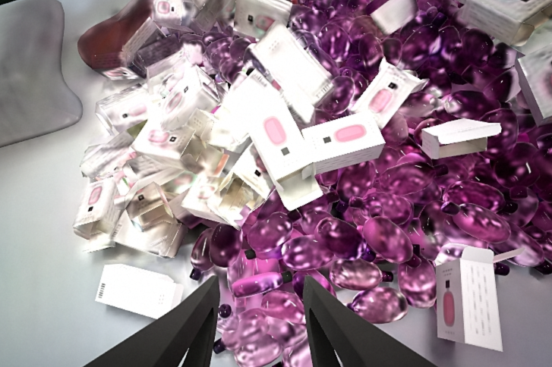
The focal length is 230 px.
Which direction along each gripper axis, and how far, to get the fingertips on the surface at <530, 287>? 31.9 cm right, 11.5 cm down and 12.4 cm forward
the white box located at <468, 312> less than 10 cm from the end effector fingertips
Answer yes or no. No
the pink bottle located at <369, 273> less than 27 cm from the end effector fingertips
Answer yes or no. Yes
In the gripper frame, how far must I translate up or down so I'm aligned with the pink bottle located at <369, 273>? 10.4 cm down
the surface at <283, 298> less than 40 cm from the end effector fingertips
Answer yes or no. Yes
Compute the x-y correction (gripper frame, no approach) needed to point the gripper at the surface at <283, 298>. 2.6 cm right and 13.3 cm down
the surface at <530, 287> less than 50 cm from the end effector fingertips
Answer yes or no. Yes
